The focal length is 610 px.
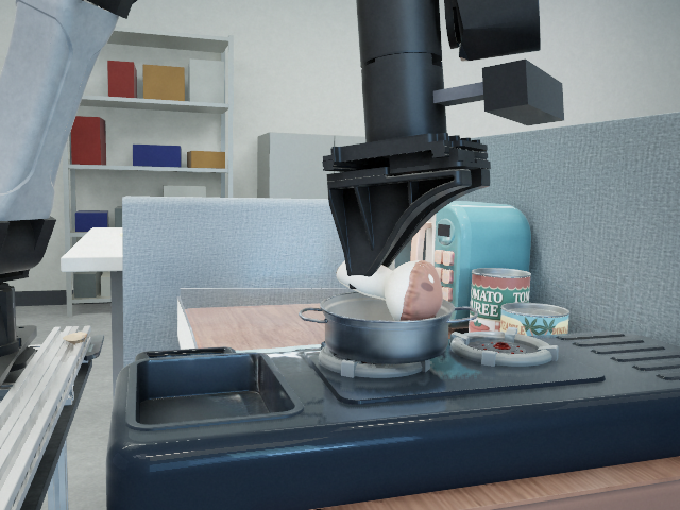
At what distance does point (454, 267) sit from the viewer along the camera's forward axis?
742 mm

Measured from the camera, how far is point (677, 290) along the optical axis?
1.825 feet

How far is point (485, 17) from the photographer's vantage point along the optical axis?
385 millimetres

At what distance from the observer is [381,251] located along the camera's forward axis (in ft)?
1.424

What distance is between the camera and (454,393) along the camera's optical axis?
15.54 inches

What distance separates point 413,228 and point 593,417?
17.0 centimetres

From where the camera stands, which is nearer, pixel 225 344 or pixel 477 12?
pixel 477 12

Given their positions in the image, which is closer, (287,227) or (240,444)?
(240,444)

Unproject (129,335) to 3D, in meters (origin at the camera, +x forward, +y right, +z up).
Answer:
(0.901, -0.310, -0.118)

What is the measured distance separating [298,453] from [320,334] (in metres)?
0.402

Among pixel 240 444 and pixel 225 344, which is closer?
pixel 240 444

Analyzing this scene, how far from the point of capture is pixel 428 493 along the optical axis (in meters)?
0.358

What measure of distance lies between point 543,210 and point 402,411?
0.454 meters

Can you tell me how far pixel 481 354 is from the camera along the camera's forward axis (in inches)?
18.09

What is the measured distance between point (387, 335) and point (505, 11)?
0.218 metres

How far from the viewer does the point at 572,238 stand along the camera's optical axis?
2.270 feet

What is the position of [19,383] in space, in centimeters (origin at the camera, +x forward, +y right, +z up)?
(52.1, -27.2, -10.9)
